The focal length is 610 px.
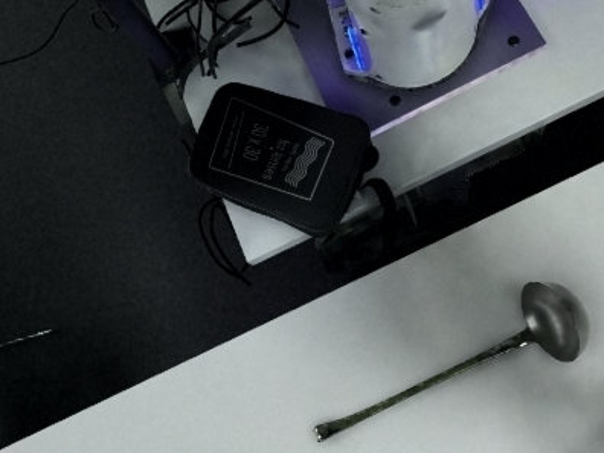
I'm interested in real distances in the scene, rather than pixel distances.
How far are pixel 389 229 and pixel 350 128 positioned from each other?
143mm

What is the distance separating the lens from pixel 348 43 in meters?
0.769

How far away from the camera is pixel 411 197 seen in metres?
1.214

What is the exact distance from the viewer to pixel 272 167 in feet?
2.346

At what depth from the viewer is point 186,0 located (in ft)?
2.903

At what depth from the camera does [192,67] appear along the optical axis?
849 millimetres

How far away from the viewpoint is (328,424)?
2.321 ft

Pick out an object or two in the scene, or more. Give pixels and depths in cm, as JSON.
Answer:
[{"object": "silver metal ladle", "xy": [562, 321], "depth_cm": 67.1}, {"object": "black case", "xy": [304, 162], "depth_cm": 70.7}]

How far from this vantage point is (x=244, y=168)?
28.48 inches

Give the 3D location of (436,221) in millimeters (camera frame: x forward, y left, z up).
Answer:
(1382, -301, 9)

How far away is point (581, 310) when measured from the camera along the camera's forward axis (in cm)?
60.8

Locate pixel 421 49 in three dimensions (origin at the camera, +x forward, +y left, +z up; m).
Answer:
(0.685, -0.130, 0.193)
